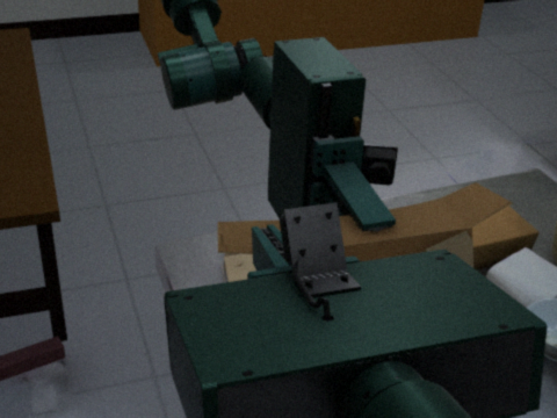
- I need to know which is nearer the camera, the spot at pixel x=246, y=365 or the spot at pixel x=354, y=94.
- The spot at pixel x=246, y=365.
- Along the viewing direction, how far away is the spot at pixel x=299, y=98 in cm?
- 60.8 centimetres.
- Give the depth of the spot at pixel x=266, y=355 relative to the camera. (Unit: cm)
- 32.4 centimetres.
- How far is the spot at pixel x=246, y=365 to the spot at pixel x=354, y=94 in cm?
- 32.4 centimetres.
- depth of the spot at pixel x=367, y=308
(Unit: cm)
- 36.1 centimetres.
